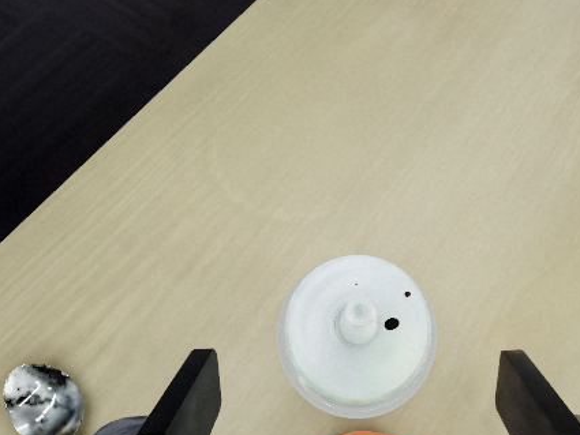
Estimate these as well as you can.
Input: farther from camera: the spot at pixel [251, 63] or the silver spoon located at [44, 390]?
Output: That would be the spot at pixel [251, 63].
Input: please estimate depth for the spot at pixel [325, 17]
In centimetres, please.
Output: Depth: 35.0 cm.
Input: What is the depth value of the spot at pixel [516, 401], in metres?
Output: 0.102 m or so.
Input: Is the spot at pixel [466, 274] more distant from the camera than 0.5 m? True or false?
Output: false
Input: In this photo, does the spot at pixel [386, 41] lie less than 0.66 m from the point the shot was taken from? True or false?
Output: true
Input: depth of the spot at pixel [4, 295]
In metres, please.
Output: Roughly 0.293 m.
